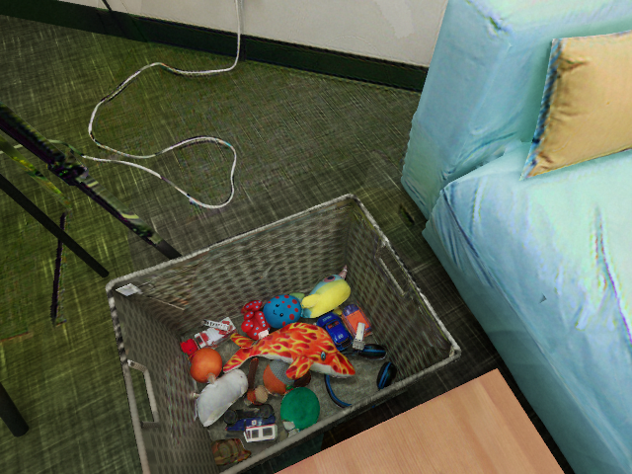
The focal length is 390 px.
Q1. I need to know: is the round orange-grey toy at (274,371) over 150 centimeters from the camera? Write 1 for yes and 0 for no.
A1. 0

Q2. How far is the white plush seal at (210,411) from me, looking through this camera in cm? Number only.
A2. 84.2

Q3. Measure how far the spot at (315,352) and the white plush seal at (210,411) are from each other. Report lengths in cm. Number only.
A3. 25.5

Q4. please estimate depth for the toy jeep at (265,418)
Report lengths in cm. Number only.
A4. 84.8

